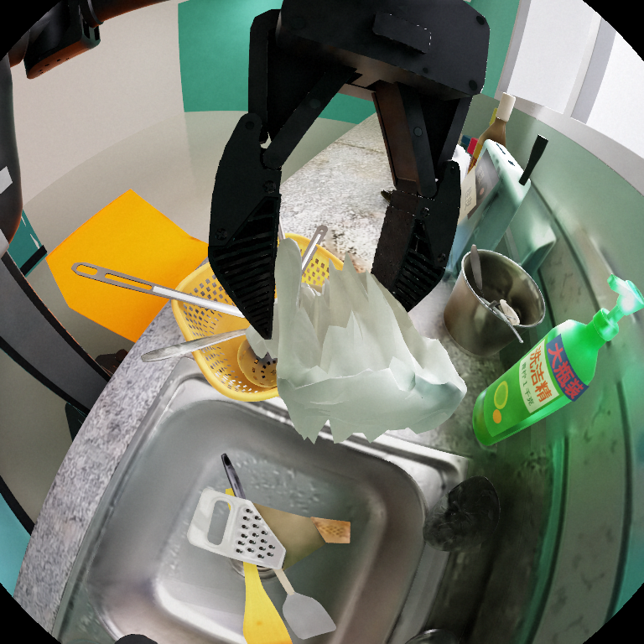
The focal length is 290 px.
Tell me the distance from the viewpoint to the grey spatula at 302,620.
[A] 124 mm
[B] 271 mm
[B] 271 mm
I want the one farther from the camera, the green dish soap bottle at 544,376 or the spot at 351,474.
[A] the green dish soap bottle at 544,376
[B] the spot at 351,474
[B] the spot at 351,474
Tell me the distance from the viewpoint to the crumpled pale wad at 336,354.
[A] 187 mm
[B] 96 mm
[B] 96 mm
